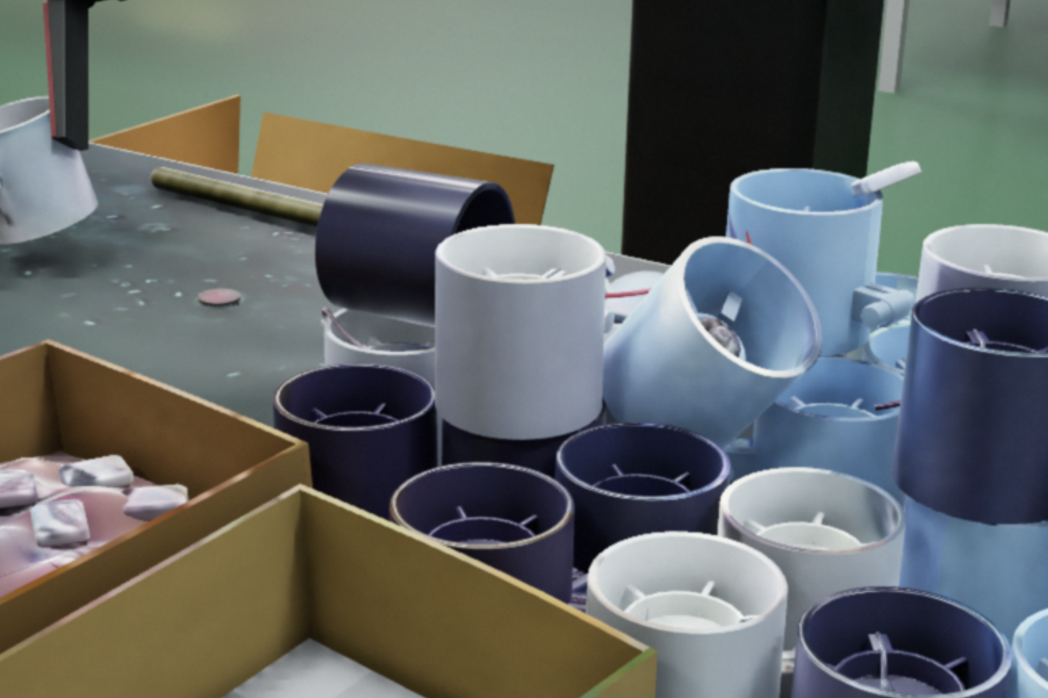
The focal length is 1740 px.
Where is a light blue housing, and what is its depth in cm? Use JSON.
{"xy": [706, 356], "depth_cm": 55.9}
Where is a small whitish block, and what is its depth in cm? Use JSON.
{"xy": [60, 526], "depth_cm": 55.3}
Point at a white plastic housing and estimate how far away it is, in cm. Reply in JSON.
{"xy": [25, 204], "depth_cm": 83.6}
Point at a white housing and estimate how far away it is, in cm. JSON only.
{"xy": [499, 299], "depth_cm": 55.0}
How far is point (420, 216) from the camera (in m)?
0.625
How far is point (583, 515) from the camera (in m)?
0.543
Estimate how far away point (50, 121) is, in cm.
83.3
